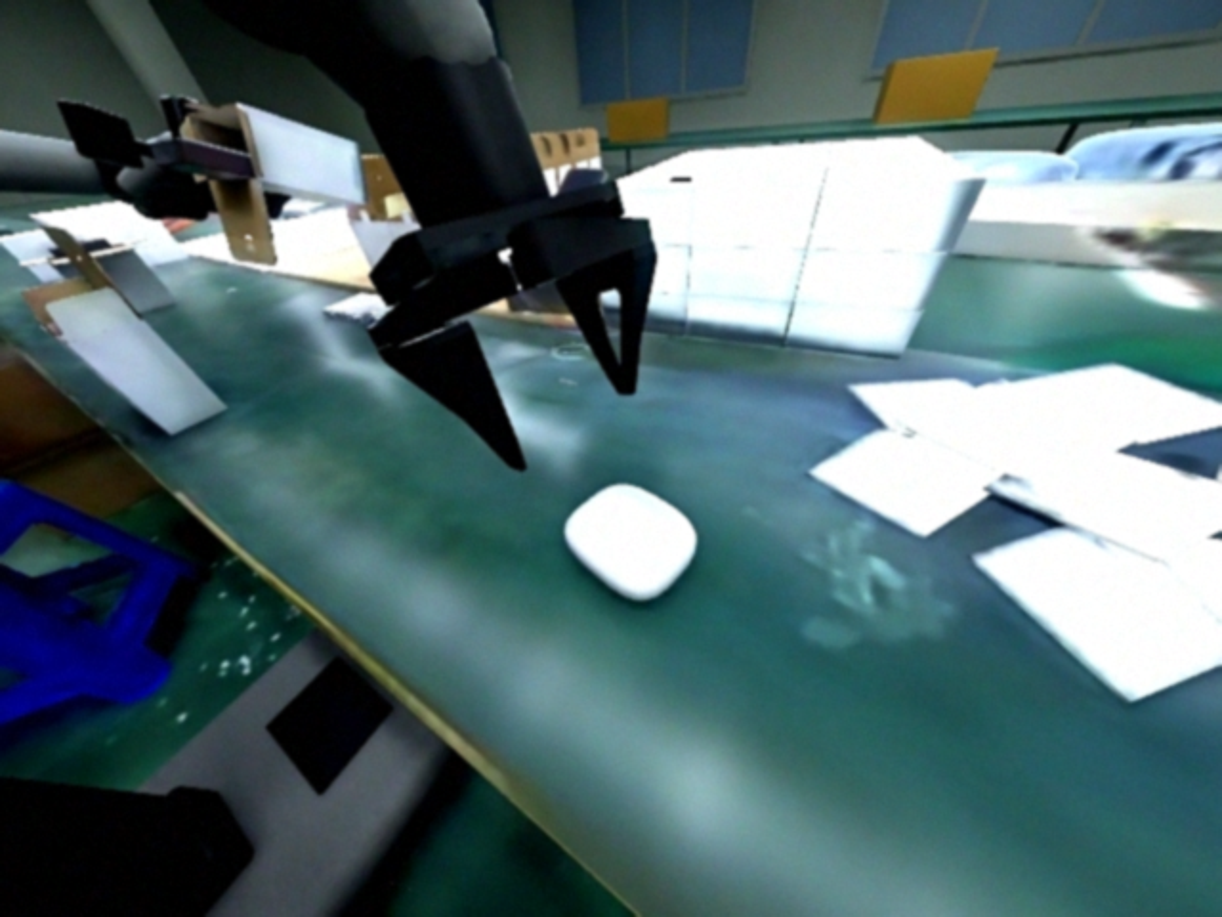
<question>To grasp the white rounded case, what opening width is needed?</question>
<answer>0.078 m.</answer>
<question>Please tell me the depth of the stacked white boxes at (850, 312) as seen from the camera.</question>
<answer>0.373 m.</answer>
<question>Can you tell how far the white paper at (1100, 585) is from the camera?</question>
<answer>0.201 m.</answer>
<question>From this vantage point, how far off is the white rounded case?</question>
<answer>0.224 m.</answer>
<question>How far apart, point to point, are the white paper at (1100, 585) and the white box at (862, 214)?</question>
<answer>0.309 m.</answer>
